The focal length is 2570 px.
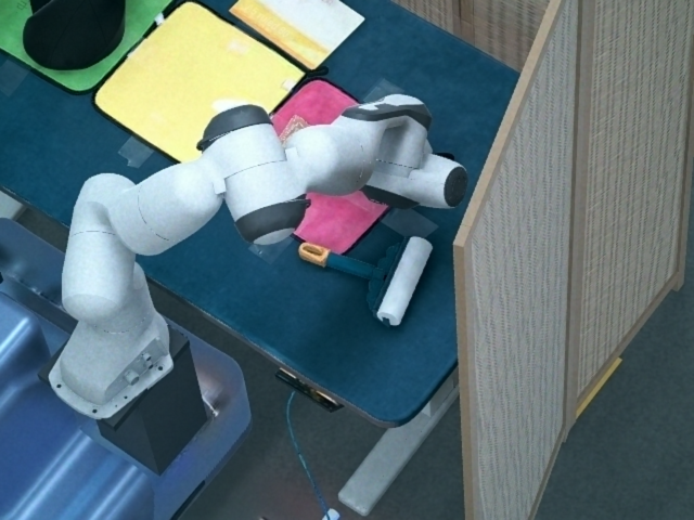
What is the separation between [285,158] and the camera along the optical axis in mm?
3930

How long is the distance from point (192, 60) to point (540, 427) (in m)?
0.93

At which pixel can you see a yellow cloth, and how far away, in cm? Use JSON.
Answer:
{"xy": [189, 60], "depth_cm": 469.1}

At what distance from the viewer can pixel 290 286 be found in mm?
4458

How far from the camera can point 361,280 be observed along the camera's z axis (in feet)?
14.62

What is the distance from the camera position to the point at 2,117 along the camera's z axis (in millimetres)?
4658

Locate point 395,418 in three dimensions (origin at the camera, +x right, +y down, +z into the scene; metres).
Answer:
(0.081, 0.267, 4.326)

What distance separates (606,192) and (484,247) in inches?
36.02

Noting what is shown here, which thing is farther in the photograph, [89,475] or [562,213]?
[89,475]

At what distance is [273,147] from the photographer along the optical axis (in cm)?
391.0

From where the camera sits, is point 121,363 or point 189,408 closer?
point 121,363

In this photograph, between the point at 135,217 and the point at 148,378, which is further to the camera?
the point at 148,378

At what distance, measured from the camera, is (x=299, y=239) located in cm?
449.7

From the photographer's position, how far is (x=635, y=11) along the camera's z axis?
406.8 cm

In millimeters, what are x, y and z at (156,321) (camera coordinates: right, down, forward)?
(-320, 103, 4328)

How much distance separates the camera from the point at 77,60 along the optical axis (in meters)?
4.66

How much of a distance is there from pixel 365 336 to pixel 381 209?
249 mm

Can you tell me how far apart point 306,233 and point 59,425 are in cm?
59.4
